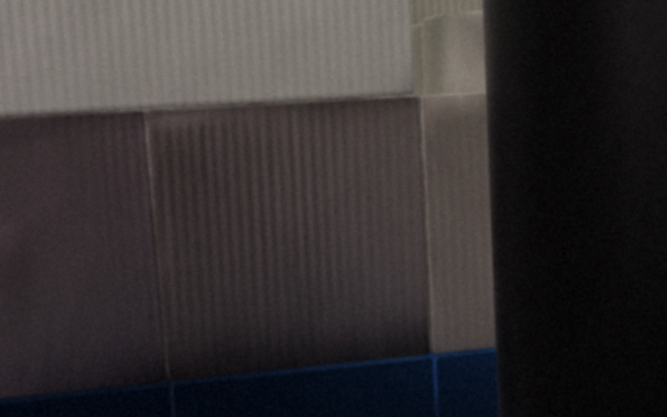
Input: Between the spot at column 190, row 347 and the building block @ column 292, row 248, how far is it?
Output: 79 mm
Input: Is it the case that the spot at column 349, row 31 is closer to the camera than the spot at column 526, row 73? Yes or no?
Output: No
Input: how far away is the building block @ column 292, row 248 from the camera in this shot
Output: 526 mm
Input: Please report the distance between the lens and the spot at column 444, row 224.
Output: 537 mm
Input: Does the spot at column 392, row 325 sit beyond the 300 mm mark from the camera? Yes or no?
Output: Yes
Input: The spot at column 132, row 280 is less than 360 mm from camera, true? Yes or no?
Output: No
